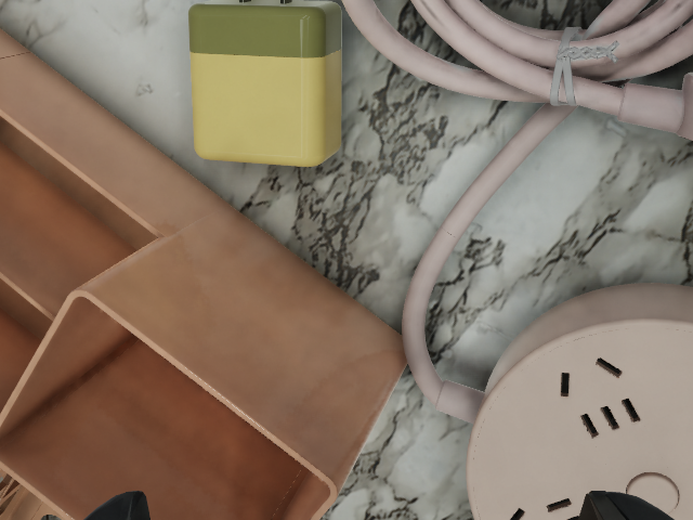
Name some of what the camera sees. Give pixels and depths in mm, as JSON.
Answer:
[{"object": "yellow plug", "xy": [246, 52], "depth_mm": 278}]

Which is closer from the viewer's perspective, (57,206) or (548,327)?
(548,327)

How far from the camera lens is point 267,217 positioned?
0.323m

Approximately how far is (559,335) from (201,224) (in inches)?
4.43

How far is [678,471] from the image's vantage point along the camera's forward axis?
0.918ft

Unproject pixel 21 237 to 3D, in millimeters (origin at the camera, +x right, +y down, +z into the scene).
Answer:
(-101, -7, 303)

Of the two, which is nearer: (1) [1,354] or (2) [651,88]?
(2) [651,88]

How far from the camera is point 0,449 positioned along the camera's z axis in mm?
272

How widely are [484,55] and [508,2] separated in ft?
0.084

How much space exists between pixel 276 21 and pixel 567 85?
82mm

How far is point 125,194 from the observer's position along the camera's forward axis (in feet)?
0.955

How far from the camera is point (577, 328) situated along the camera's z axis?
0.276 metres

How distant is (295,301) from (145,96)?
86mm

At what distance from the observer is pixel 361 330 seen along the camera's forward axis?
0.309 metres

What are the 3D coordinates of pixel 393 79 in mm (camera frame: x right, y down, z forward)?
(14, -55, 297)

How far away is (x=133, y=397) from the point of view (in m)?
0.322

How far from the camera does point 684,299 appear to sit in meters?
0.281

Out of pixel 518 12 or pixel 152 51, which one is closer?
pixel 518 12
